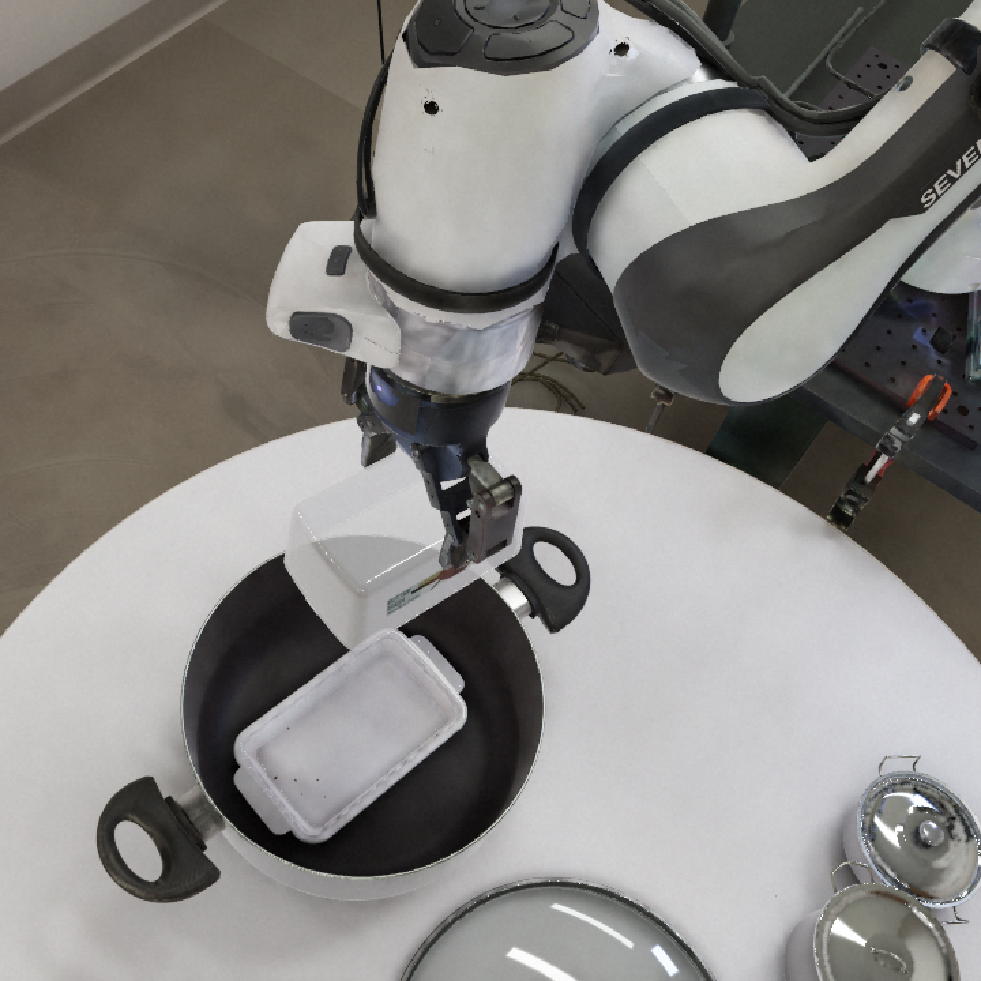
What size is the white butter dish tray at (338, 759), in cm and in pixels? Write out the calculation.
Actual span ≈ 18.0 cm
Edge pixels: (254, 810), (442, 656)
Span in the image = √((442 − 254)² + (810 − 656)²) = 243 px
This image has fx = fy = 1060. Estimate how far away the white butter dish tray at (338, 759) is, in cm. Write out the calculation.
Distance from the camera = focal length × actual span / span in the image = 1060 × 18.0 / 243 = 78.5 cm
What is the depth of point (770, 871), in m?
0.795
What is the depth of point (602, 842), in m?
0.790
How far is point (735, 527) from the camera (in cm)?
95.7
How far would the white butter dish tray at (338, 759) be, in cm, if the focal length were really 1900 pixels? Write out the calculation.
Distance from the camera = focal length × actual span / span in the image = 1900 × 18.0 / 243 = 140.7 cm
